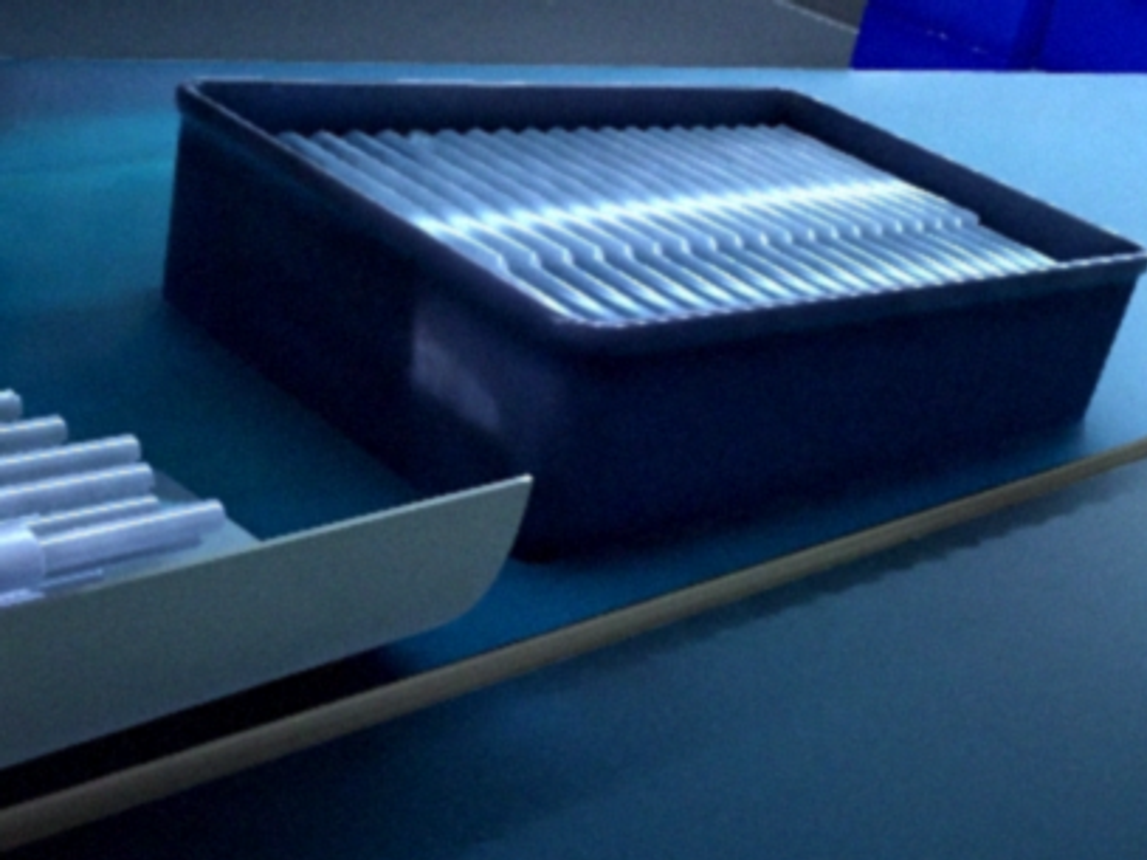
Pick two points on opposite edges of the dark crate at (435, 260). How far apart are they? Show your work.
Actual span ≈ 28.5 cm
Edges: (183, 317), (1118, 330)
Span in the image = √((1118 − 183)² + (330 − 317)²) = 935 px
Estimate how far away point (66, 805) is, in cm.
29.6
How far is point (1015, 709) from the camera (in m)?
0.42
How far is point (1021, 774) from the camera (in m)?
0.39
